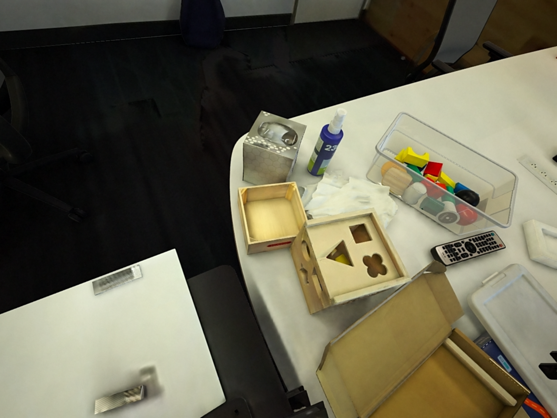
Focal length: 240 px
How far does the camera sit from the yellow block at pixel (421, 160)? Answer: 66.4 centimeters
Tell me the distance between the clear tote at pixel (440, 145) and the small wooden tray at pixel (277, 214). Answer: 48.9 centimeters
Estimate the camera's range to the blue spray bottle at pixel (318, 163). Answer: 60.7 centimeters
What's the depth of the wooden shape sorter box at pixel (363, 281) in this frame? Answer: 39.1 centimeters
